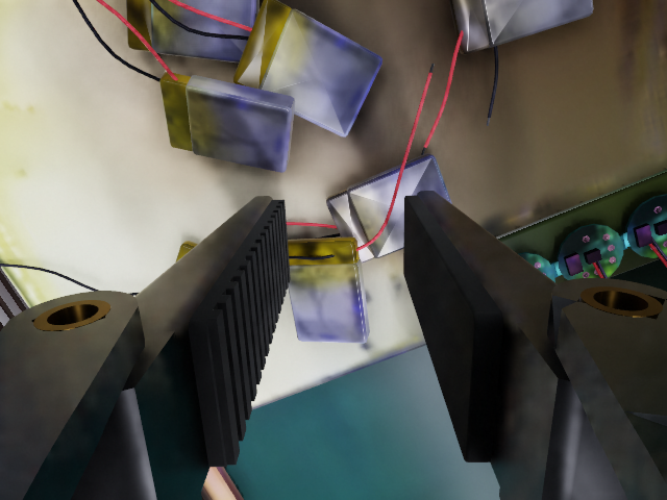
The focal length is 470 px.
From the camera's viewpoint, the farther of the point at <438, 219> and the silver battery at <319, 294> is the silver battery at <319, 294>.
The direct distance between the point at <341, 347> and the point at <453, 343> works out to 0.077m.
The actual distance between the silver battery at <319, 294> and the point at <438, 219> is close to 0.045m.
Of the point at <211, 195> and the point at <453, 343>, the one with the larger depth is the point at <211, 195>.
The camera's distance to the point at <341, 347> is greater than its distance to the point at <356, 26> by 0.027m.
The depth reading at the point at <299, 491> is 0.205m.
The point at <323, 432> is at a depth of 0.195m.
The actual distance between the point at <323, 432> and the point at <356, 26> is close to 0.156m.
